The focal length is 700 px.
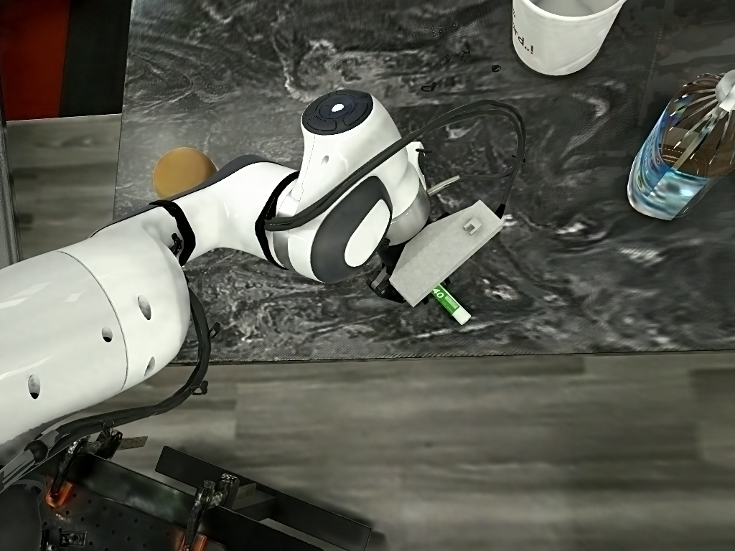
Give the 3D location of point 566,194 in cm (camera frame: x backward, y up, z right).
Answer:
(-96.1, 11.3, 27.5)

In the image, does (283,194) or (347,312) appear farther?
(347,312)

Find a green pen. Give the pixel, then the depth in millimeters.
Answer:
[442,295], 931 millimeters

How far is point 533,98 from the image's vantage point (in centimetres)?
100.0

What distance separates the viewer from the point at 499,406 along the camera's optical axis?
6.070ft

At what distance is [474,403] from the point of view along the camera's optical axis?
6.103ft

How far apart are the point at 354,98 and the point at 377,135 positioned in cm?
4.0

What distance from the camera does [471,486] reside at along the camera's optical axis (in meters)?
1.812

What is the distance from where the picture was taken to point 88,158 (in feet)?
7.158

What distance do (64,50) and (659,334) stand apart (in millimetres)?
2118

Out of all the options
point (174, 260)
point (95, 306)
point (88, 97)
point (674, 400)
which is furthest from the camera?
point (88, 97)

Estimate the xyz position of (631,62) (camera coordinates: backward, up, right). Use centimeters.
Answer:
(-99.5, 30.4, 37.7)

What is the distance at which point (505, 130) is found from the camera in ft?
3.262

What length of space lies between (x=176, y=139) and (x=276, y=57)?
0.651ft

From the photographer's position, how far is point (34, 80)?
227.4 cm

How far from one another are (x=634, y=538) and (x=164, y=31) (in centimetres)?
157.0

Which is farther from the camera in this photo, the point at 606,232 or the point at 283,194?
the point at 606,232

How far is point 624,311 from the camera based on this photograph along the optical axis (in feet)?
3.000
